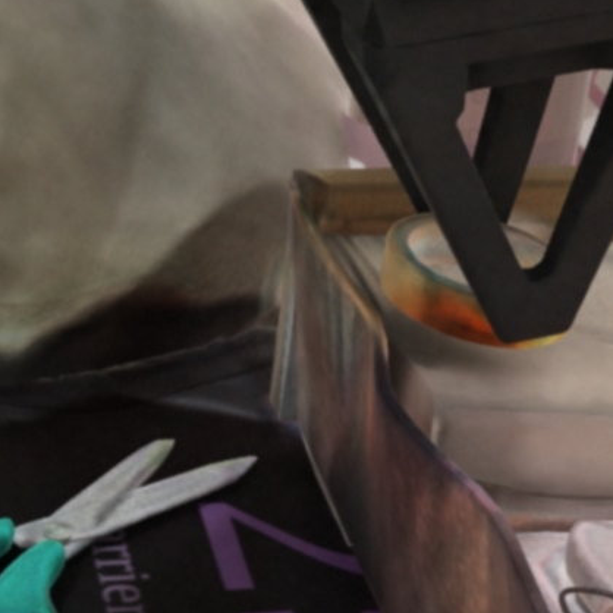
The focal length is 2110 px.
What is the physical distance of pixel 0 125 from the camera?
445mm

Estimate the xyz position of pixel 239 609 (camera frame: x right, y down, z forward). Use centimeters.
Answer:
(-1.3, 6.1, 42.7)

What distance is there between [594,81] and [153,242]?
9.91 inches

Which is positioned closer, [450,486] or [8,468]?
[450,486]

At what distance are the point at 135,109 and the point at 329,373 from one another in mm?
74

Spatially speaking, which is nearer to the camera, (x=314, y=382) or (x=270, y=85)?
(x=314, y=382)

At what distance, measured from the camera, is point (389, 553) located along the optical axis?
1.350 feet

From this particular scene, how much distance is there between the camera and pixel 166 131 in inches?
18.69

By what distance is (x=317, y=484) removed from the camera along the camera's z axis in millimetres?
474

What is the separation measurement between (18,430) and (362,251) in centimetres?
8.7

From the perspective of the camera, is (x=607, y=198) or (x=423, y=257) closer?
(x=607, y=198)

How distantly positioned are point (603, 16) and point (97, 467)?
0.552 ft

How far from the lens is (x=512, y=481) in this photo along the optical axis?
0.41 m

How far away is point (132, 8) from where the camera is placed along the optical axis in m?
0.47

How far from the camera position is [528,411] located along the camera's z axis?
40.7cm

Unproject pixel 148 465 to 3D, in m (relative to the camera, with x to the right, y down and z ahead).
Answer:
(-0.035, 0.035, 0.469)

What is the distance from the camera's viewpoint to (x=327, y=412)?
46.1 centimetres

